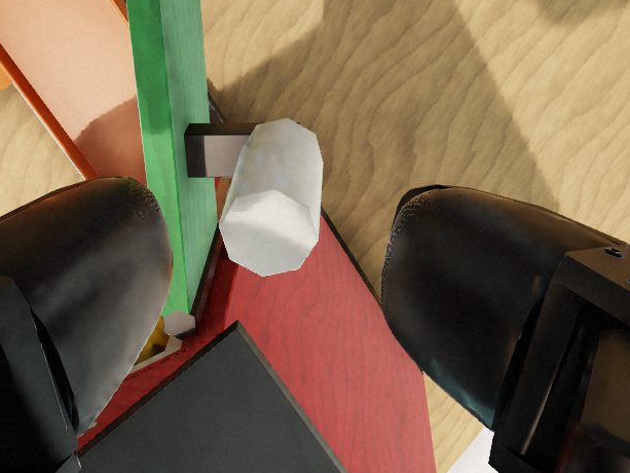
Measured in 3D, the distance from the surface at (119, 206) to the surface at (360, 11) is 144mm.
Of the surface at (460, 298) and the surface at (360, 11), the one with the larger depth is the surface at (360, 11).
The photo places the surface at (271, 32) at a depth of 238mm.
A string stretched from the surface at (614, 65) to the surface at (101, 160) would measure 143mm.
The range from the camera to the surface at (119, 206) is 107mm.
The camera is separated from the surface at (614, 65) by 238mm.
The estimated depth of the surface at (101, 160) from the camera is 246mm.
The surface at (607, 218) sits 259mm from the camera.
